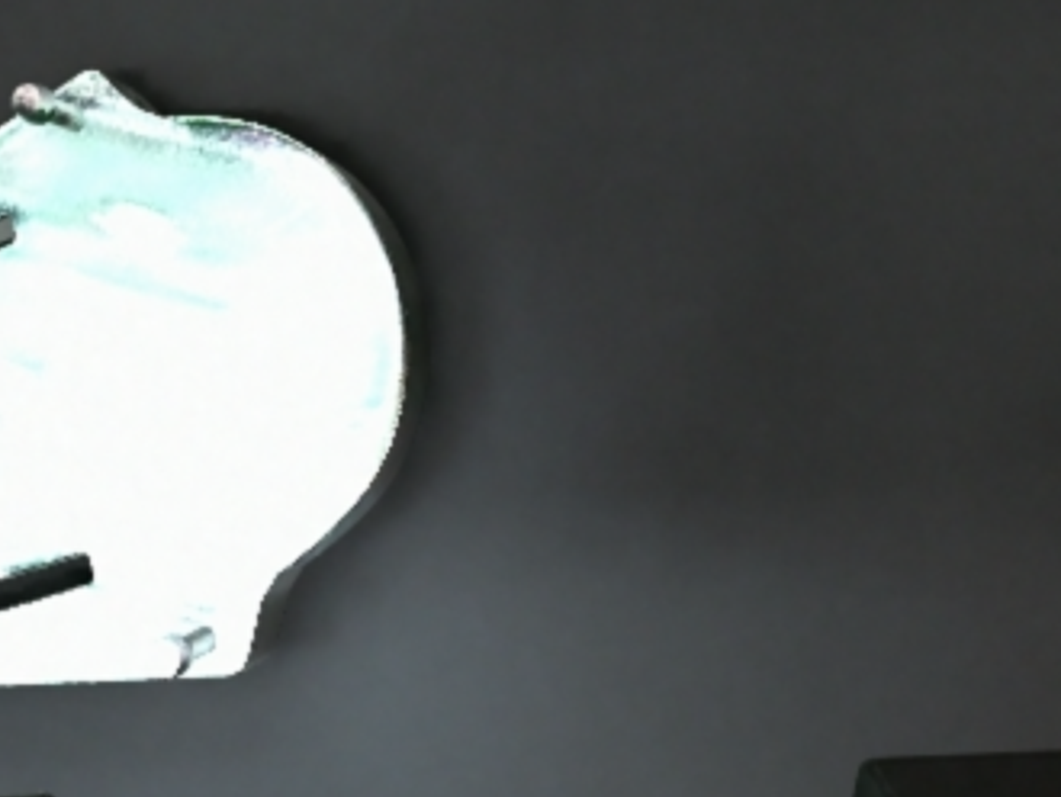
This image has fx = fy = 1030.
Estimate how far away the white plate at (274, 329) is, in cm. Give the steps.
Real span: about 17.7 cm
Edge pixels: (22, 86), (46, 684)
Apparent span = sqrt((46 - 22)^2 + (684 - 86)^2) = 598 px
Depth = focal length * real span / apparent span = 1030 * 17.7 / 598 = 30.5 cm
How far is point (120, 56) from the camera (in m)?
0.34
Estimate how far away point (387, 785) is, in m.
0.30
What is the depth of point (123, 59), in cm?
34.2
